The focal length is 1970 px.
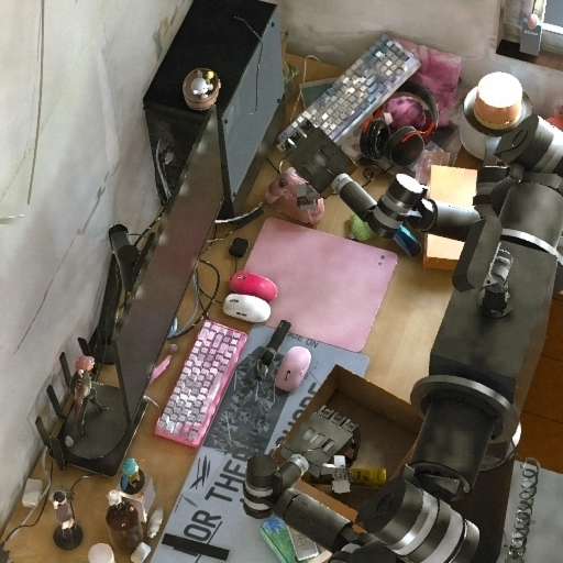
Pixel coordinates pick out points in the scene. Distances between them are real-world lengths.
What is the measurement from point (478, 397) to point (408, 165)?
1.270 m

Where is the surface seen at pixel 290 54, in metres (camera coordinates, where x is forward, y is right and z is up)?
(5.176, 0.025, 0.596)

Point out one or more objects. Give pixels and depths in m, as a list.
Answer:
- pink mouse (296, 361): 4.633 m
- brown bottle (128, 529): 4.336 m
- orange cylinder (490, 96): 4.786 m
- pink keyboard (208, 357): 4.663 m

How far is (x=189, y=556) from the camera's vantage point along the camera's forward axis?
4417 millimetres

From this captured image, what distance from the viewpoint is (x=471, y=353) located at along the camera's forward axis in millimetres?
3779

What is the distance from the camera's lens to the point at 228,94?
14.933 ft

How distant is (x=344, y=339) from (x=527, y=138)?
2.714 ft

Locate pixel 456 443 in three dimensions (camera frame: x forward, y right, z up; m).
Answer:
(3.740, 0.333, -0.308)

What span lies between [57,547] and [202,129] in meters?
1.014

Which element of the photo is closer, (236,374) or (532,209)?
(532,209)

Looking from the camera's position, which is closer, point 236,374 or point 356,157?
point 236,374

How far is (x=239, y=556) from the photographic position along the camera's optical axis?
4414 mm

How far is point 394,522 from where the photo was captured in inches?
143.13

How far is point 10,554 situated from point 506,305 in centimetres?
133.9

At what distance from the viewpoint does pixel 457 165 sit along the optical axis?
4970mm

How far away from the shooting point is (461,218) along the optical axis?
4395mm

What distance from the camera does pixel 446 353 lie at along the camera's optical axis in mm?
3781

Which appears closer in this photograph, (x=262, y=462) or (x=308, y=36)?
(x=262, y=462)
